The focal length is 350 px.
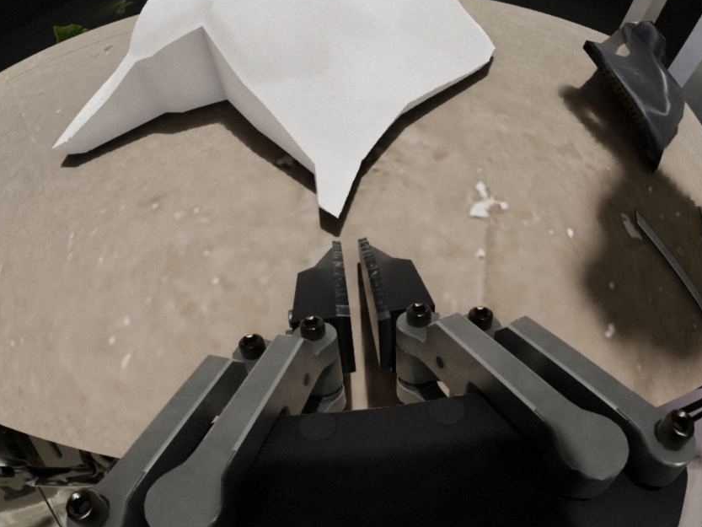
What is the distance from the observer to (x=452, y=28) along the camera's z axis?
179 millimetres

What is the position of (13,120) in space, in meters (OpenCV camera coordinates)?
(-0.294, -0.130, 0.184)

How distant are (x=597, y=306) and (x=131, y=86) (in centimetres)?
26.0

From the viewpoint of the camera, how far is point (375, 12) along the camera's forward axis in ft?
0.54

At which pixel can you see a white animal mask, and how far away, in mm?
(309, 92), 140 mm

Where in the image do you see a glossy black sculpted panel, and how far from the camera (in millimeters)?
(624, 71), 195 millimeters

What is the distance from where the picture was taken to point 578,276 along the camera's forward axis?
14.2 centimetres

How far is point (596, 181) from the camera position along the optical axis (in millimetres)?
169

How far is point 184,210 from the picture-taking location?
0.482ft

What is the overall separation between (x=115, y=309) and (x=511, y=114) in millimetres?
237

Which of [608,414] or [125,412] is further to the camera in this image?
[125,412]

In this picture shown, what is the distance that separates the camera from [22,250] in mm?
134

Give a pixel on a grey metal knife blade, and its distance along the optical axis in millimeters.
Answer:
(656, 242), 152 millimeters

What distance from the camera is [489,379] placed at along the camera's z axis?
0.05m

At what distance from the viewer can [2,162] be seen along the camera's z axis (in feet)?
0.54

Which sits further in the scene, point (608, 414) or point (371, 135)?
point (371, 135)

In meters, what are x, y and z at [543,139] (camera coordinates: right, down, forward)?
(0.116, -0.074, 0.179)

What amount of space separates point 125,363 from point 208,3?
17.1 cm

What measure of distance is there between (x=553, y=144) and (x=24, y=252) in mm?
313

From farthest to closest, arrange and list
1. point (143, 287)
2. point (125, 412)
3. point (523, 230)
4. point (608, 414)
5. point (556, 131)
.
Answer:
1. point (556, 131)
2. point (523, 230)
3. point (143, 287)
4. point (125, 412)
5. point (608, 414)
